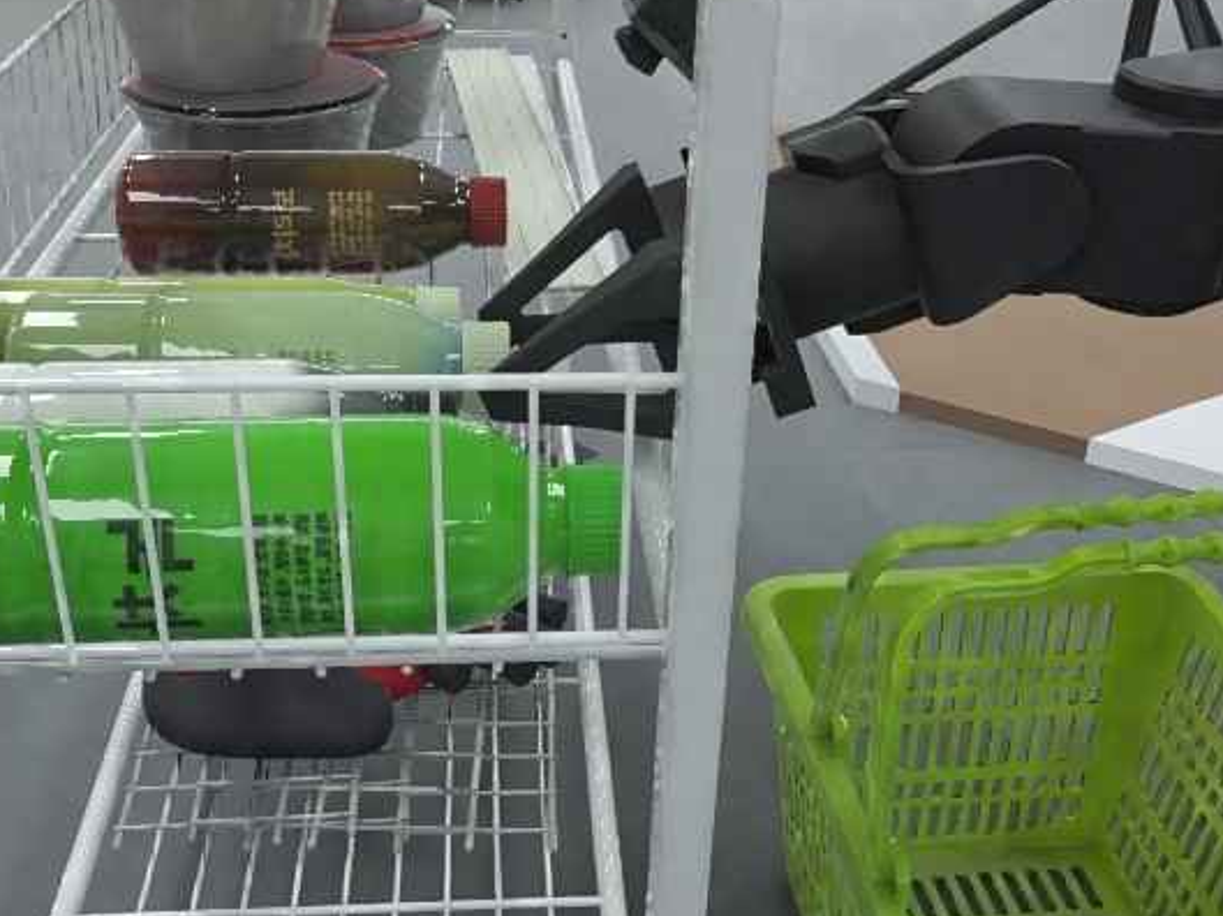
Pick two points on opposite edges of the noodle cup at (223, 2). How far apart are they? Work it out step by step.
True span ≈ 9.8 cm
Edges: (111, 2), (334, 2)
Span in the image = 334 - 111 = 223 px
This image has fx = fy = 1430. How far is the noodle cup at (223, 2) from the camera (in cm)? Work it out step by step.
Depth = focal length × true span / span in the image = 1430 × 9.8 / 223 = 62.8 cm
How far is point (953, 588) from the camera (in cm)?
52.1
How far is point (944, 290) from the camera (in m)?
0.456
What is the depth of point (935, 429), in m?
1.315
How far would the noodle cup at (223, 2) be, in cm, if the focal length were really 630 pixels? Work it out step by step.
Depth = focal length × true span / span in the image = 630 × 9.8 / 223 = 27.7 cm
